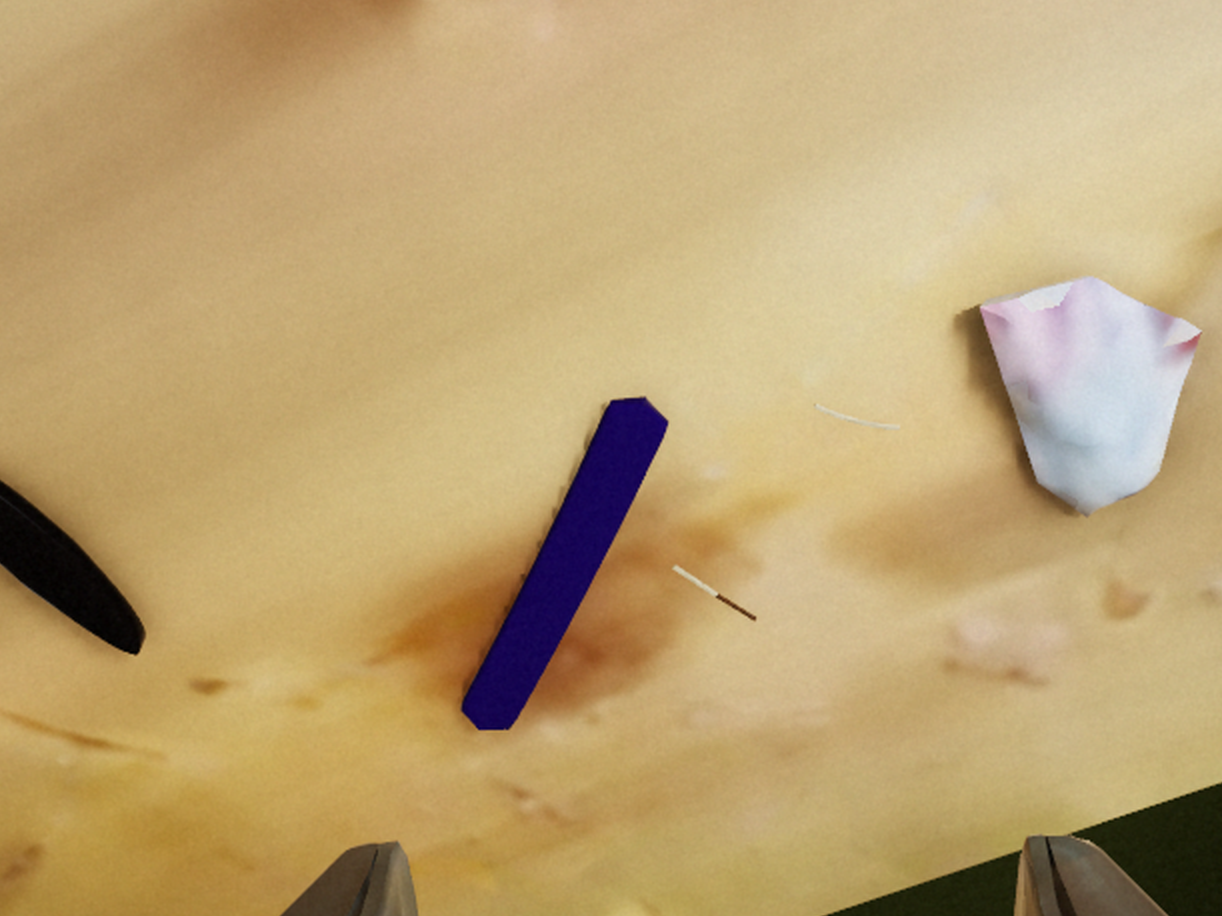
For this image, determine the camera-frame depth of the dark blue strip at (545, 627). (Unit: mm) I'd say 307 millimetres.
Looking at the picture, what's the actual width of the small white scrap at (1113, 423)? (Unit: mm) I'd put it at 29 millimetres.
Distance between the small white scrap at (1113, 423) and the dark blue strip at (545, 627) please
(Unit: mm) Approximately 106 millimetres.
